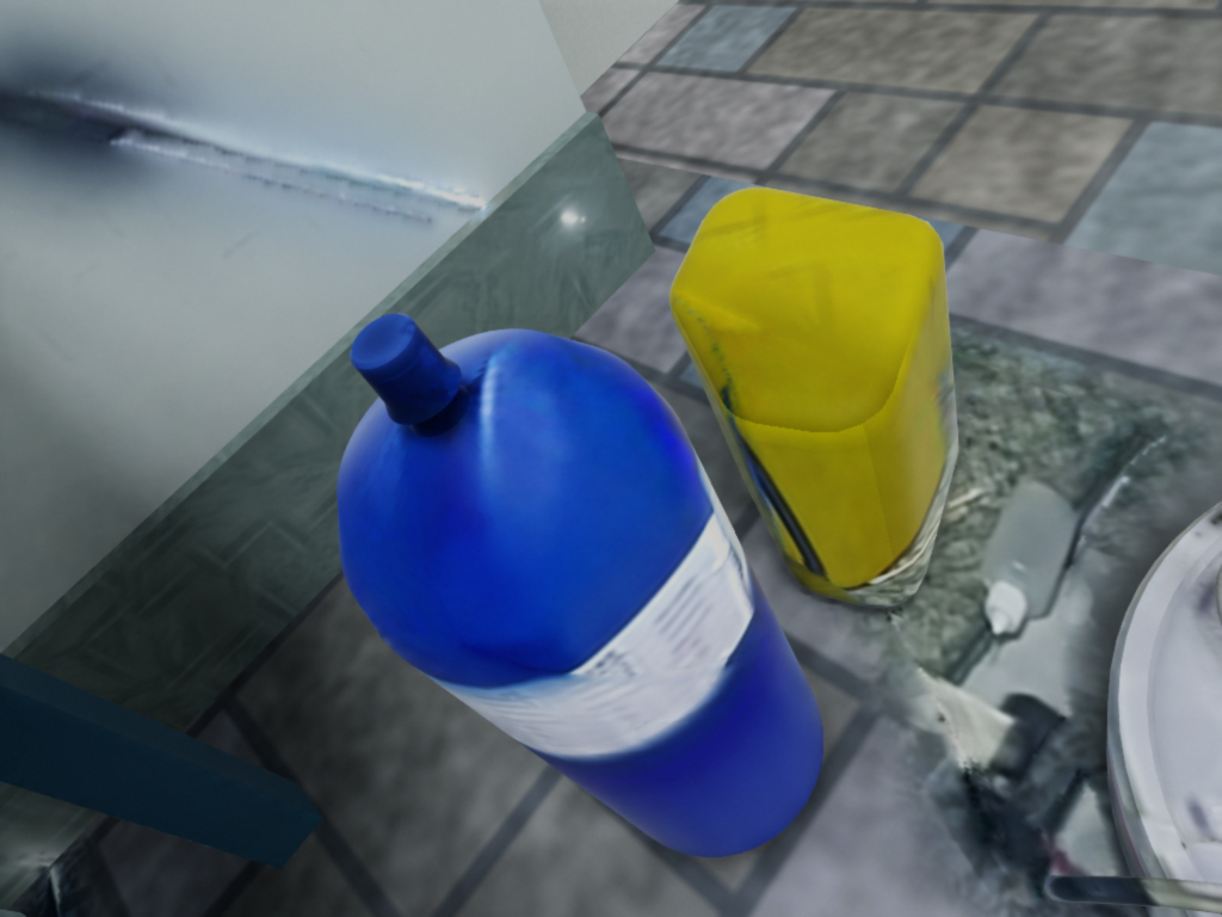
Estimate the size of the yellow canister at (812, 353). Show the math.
True span ≈ 20.1 cm
Endpoints: (800, 193), (831, 597)
Span in pixels = √((831 - 800)² + (597 - 193)²) = 405 px
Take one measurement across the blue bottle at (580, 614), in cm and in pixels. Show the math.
True span ≈ 10.3 cm
Endpoints: (499, 728), (696, 454)
Span in pixels = √((696 - 499)² + (728 - 454)²) = 337 px
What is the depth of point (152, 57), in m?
0.41
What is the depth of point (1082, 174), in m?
0.56
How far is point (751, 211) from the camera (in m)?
0.40
